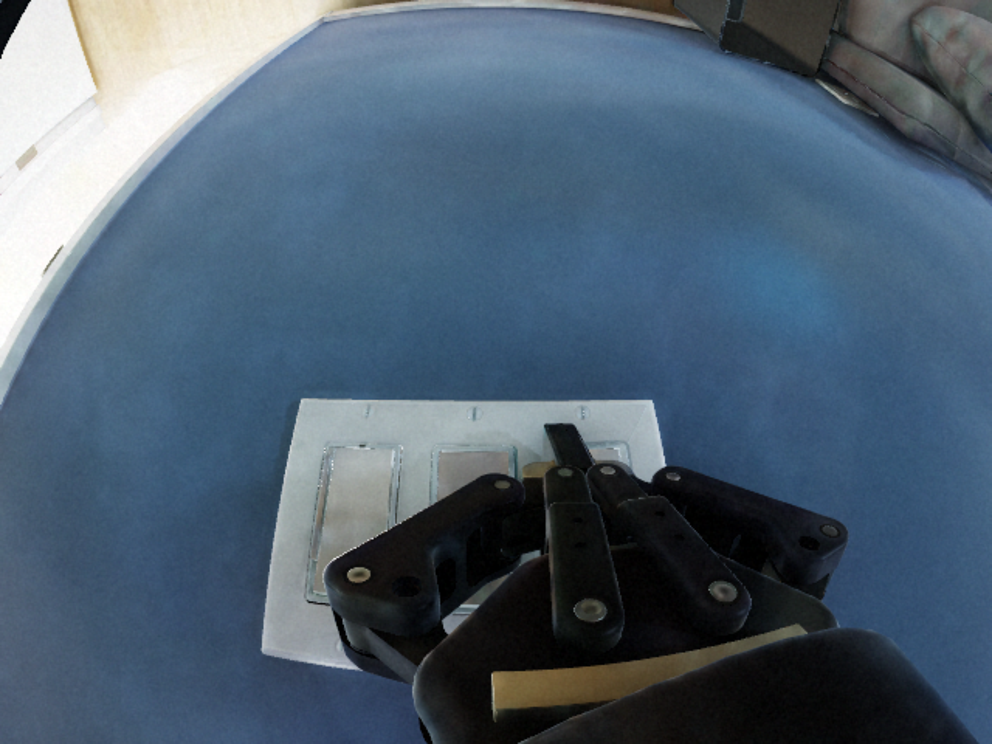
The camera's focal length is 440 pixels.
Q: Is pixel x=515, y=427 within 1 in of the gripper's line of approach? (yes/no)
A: Yes.
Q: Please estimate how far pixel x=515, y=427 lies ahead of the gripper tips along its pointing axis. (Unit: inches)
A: Roughly 0.7 in.
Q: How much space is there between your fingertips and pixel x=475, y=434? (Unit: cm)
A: Roughly 3.5 cm.
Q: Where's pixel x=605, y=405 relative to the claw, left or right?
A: Right.
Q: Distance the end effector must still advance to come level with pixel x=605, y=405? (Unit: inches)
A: Roughly 0.9 in.
